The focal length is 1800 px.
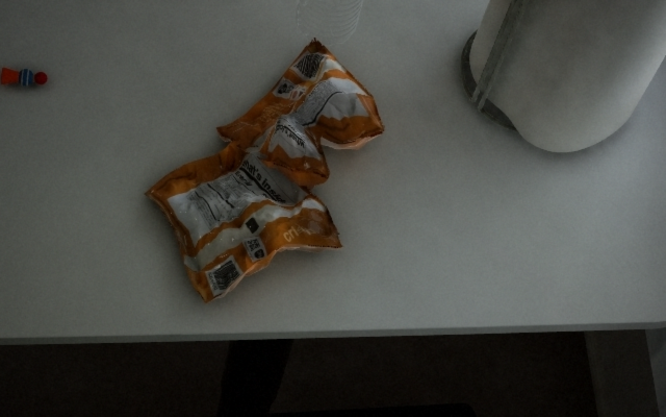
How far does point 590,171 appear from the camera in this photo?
173.4cm

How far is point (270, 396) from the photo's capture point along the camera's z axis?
212.5 cm

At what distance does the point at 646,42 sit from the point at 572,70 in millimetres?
72

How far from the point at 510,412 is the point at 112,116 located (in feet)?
3.043

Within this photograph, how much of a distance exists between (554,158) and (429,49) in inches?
6.48

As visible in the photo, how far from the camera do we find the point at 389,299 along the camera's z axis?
164.2 centimetres

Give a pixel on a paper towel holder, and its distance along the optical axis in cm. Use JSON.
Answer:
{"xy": [495, 47], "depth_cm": 165.2}

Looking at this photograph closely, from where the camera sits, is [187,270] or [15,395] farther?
[15,395]

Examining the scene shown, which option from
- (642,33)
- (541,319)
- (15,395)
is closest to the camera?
(642,33)

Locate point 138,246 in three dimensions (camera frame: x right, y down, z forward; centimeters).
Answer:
(-17.6, 3.4, 163.2)

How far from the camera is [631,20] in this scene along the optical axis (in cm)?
151.5

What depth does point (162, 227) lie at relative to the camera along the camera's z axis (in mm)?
1644

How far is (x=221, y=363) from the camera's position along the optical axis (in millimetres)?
2394

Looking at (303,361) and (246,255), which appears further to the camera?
(303,361)

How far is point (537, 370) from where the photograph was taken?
8.048 ft

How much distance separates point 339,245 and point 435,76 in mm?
232

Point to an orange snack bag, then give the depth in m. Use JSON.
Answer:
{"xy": [308, 118], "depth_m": 1.651}

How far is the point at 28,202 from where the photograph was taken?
163.6cm

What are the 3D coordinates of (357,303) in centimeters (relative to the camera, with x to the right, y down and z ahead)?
(2.2, 8.6, 163.6)
